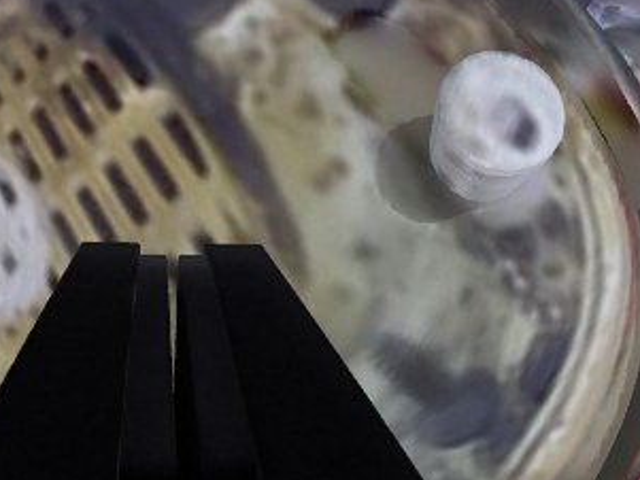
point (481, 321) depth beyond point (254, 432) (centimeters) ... 4.6
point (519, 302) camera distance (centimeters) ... 7.6
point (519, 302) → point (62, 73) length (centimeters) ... 8.5
